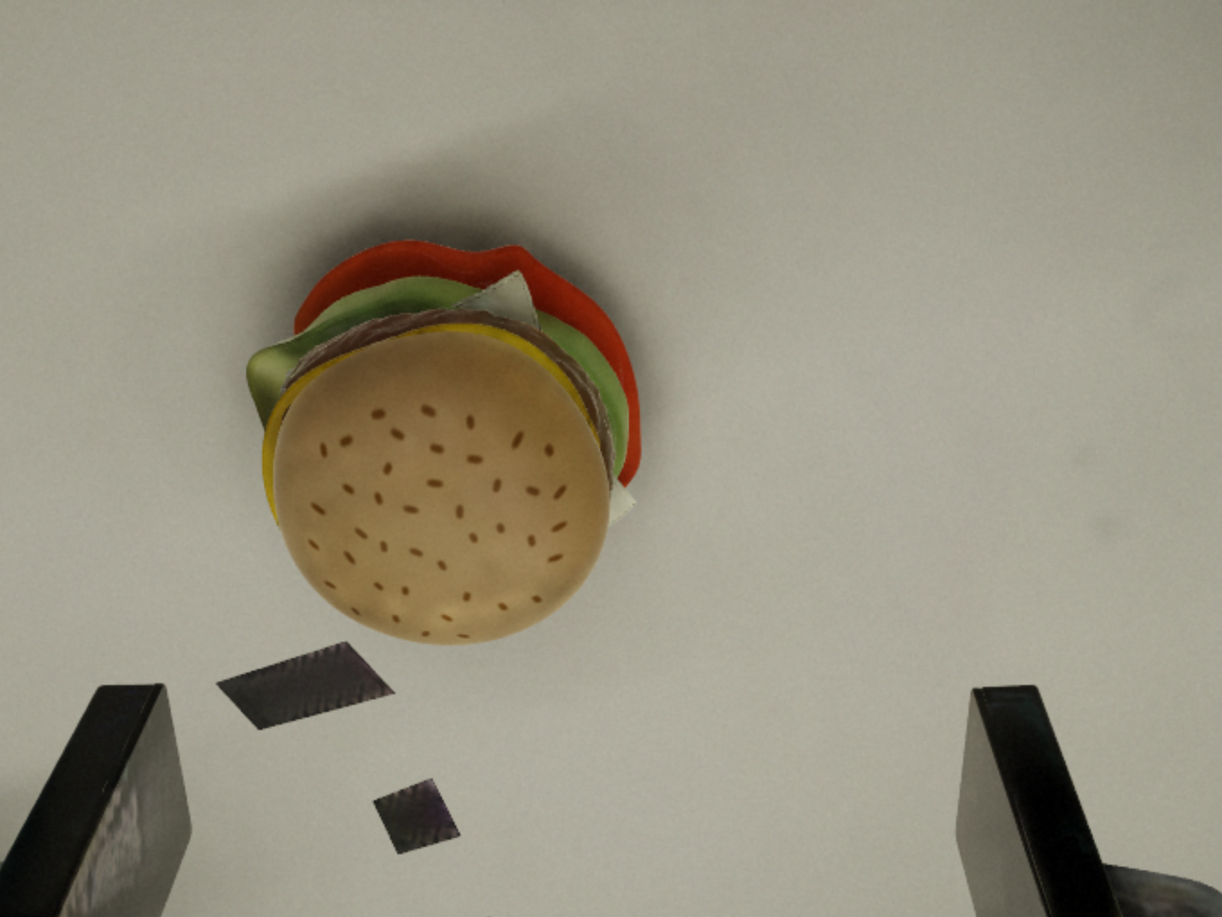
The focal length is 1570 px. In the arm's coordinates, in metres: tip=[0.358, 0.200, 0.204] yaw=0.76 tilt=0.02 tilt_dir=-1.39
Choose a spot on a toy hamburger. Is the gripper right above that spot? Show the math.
Toy hamburger: pixel (381, 445)
Where the gripper would land: (609, 207)
Gap right in the picture: about -0.040 m
Gap up in the picture: about -0.023 m
Picture right, in the arm's axes = (cos(yaw), sin(yaw)) = (cos(0.76), sin(0.76)) = (0.725, 0.689)
Picture up, in the arm's axes = (-sin(yaw), cos(yaw)) = (-0.689, 0.725)
Move = gap right * picture right + gap up * picture up = -0.040 * (0.725, 0.689) + (-0.023) * (-0.689, 0.725) = (-0.013, -0.044) m
New position = tip + move = (0.358, 0.200) + (-0.013, -0.044) = (0.345, 0.156) m
Distance to move = sqrt((-0.013)^2 + (-0.044)^2) = 0.046 m
Lined up (within 0.02 m)? 0.046 >= 0.02, so no
